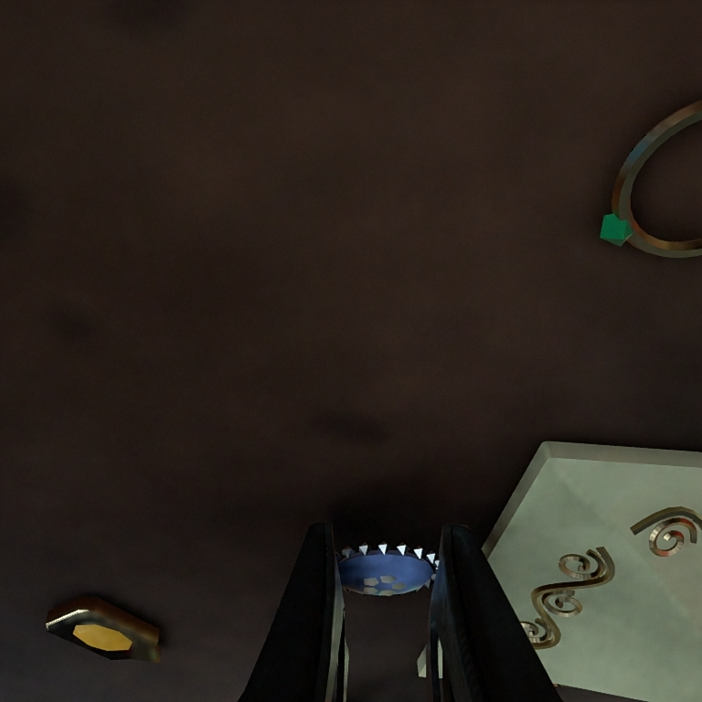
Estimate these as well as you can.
Query: Depth reading at the blue oval cameo pendant at pixel <369, 566> in metres? Format: JSON
Result: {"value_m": 0.112}
Query: Which is further into the scene, the gold ring at pixel <620, 221> or the point at <632, 537>? Format: JSON
Result: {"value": "point at <632, 537>"}
Query: Of the point at <314, 562> and the point at <524, 578>, is the latter farther from the camera? Format: JSON
Result: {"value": true}
Query: Need depth of the point at <686, 549> from the camera. Use metres. Format: JSON
Result: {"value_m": 0.115}
Query: From the camera, how far is the point at <95, 645> in metres? Format: JSON
Result: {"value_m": 0.138}
Query: Could you tell me how far apart the blue oval cameo pendant at pixel <369, 566> and the gold ring at pixel <620, 221> really are in metres? Format: JSON
Result: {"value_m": 0.062}
Query: Need depth of the point at <315, 696> from the camera. Use metres. Format: JSON
Result: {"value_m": 0.080}
Query: Camera distance of the point at <480, 574> in metres? Format: JSON
Result: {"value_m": 0.102}
